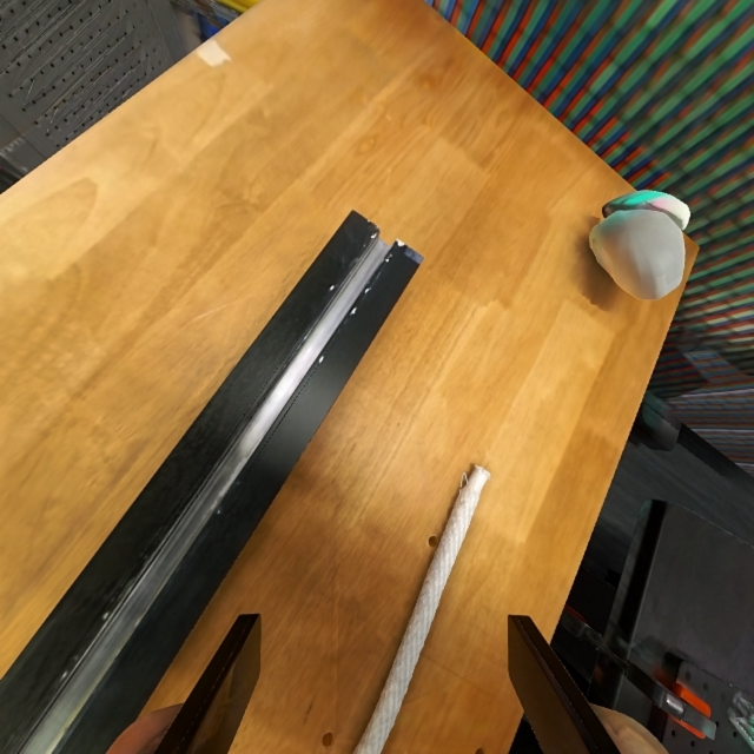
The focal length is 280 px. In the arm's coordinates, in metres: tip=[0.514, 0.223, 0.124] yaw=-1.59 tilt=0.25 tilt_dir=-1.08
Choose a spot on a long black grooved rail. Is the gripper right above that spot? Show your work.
Long black grooved rail: pixel (226, 455)
Spot straight below the gripper: (344, 505)
Gap right in the image ≈ -0.081 m
Gap up in the image ≈ 0.051 m
Image right, in the arm's axes = (cos(yaw), sin(yaw)) = (cos(-1.59), sin(-1.59)) = (-0.019, -1.000)
Image up, in the arm's axes = (-sin(yaw), cos(yaw)) = (1.000, -0.019)
Move = gap right × image right + gap up × image up = -0.081 × (-0.019, -1.000) + 0.051 × (1.000, -0.019) = (0.053, 0.080) m
Target = tip + move = (0.514, 0.223) + (0.053, 0.080) = (0.567, 0.303) m
Length of the move = √(0.053² + 0.080²) = 0.096 m
Lined up (within 0.02 m)? 0.096 ≥ 0.02, so no
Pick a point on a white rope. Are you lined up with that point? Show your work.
White rope: pixel (464, 514)
Spot straight below the gripper: (344, 505)
Gap right in the image ≈ 0.103 m
Gap up in the image ≈ -0.009 m
Image right, in the arm's axes = (cos(yaw), sin(yaw)) = (cos(-1.59), sin(-1.59)) = (-0.019, -1.000)
Image up, in the arm's axes = (-sin(yaw), cos(yaw)) = (1.000, -0.019)
Move = gap right × image right + gap up × image up = 0.103 × (-0.019, -1.000) + (-0.009) × (1.000, -0.019) = (-0.011, -0.103) m
Target = tip + move = (0.514, 0.223) + (-0.011, -0.103) = (0.503, 0.120) m
Length of the move = √((-0.011)² + (-0.103)²) = 0.104 m
Lined up (within 0.02 m)? 0.104 ≥ 0.02, so no
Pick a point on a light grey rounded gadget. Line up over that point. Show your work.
Light grey rounded gadget: pixel (626, 250)
Spot straight below the gripper: (344, 505)
Gap right in the image ≈ 0.269 m
Gap up in the image ≈ 0.240 m
Image right, in the arm's axes = (cos(yaw), sin(yaw)) = (cos(-1.59), sin(-1.59)) = (-0.019, -1.000)
Image up, in the arm's axes = (-sin(yaw), cos(yaw)) = (1.000, -0.019)
Move = gap right × image right + gap up × image up = 0.269 × (-0.019, -1.000) + 0.240 × (1.000, -0.019) = (0.235, -0.274) m
Target = tip + move = (0.514, 0.223) + (0.235, -0.274) = (0.749, -0.051) m
Length of the move = √(0.235² + (-0.274)²) = 0.361 m
Lined up before the move (within 0.02 m)? 0.361 ≥ 0.02, so no
